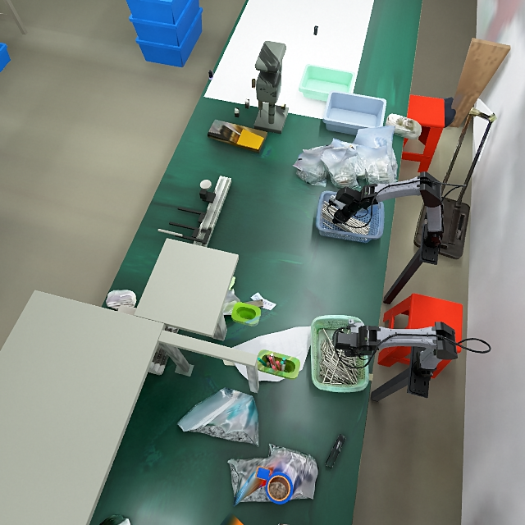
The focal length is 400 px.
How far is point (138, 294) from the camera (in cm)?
180.7
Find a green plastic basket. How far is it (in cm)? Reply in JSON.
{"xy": [317, 338], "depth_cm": 171.1}
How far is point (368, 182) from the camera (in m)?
2.034
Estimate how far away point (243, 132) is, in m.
2.216
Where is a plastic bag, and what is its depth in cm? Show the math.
Position in the image: (220, 420)
Endpoints: (217, 437), (227, 388)
Size in the image = √((227 - 217)² + (437 - 388)²) = 50 px
Real size ≈ 18.5 cm
Depth = focal length · real size / size in the image = 400 · 18.5 / 50 = 148.0 cm
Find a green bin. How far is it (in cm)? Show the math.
Position in the image: (310, 84)
Endpoints: (301, 79), (351, 88)
Size in the image = √((351 - 301)² + (88 - 79)²) = 51 px
Real size ≈ 29.6 cm
Depth = focal length · real size / size in the image = 400 · 29.6 / 51 = 232.2 cm
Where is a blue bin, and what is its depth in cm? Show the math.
Position in the image: (358, 116)
Endpoints: (324, 109), (383, 119)
Size in the image = √((383 - 324)² + (119 - 109)²) = 60 px
Real size ≈ 32.0 cm
Depth = focal length · real size / size in the image = 400 · 32.0 / 60 = 213.3 cm
